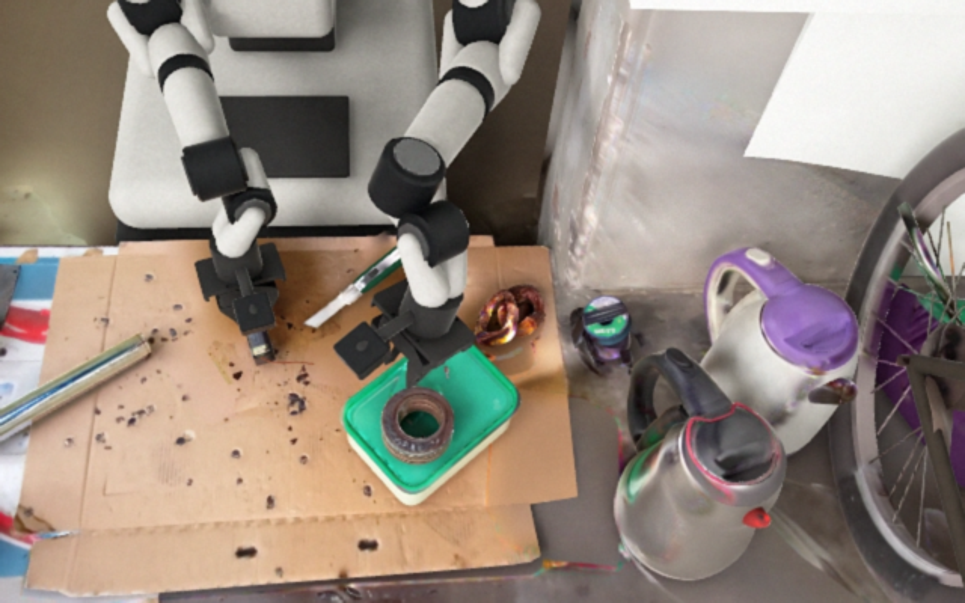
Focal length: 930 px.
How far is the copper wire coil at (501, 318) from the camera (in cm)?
130.2
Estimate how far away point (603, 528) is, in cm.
114.7
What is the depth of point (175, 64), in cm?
110.6
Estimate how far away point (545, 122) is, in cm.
164.1
